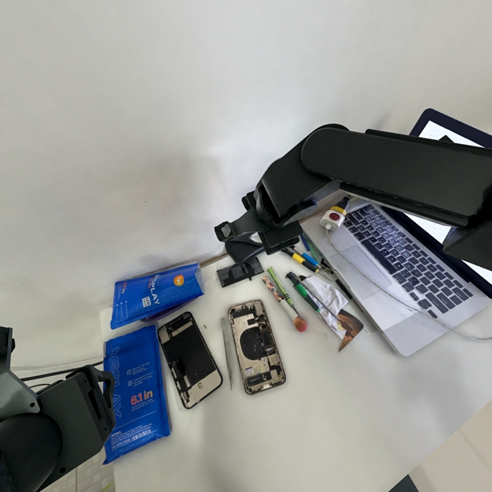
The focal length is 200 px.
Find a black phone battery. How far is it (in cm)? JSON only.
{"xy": [225, 280], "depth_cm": 44.2}
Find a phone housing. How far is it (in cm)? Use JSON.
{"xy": [259, 367], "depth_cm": 35.2}
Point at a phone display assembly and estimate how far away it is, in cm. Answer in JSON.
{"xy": [190, 384], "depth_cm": 34.1}
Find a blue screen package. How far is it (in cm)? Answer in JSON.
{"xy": [132, 296], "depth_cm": 35.9}
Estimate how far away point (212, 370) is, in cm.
35.1
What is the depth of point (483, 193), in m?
0.141
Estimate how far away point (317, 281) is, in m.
0.433
